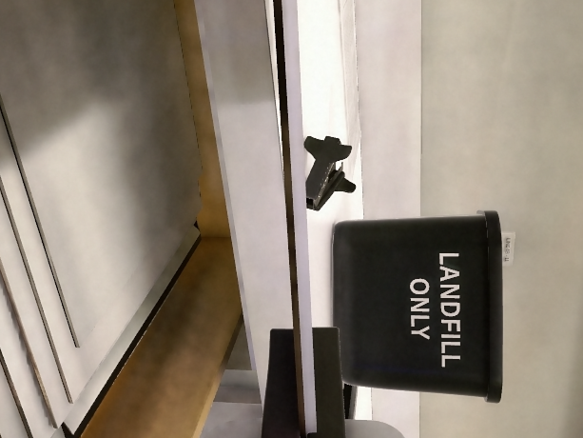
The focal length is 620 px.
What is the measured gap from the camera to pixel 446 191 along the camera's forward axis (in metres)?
1.066

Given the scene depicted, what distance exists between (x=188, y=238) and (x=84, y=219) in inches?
9.26

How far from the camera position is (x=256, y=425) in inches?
4.73

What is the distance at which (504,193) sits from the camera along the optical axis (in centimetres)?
105.0

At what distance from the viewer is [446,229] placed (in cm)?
60.7

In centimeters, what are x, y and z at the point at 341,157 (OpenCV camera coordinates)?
(3.8, -4.6, 46.3)

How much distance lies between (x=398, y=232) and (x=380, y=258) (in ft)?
0.103

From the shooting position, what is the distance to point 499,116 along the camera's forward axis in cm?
98.8

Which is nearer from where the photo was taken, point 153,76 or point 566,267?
point 153,76

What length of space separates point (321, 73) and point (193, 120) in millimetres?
136

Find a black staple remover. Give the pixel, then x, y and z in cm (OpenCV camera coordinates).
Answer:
(320,182), at (2.2, -2.7, 46.1)

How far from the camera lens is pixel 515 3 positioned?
2.964ft

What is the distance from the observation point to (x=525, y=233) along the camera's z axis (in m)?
1.080

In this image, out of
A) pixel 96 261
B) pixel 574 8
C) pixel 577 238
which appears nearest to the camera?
pixel 96 261

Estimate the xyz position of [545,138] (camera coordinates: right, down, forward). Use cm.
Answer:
(41.1, -13.0, 99.3)

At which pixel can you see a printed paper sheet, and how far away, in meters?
[352,94], 0.852 meters

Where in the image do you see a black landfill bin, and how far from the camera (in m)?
(422, 316), 0.608 m

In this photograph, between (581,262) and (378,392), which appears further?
(378,392)

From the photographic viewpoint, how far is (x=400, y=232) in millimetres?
617

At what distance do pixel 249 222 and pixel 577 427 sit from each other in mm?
1130
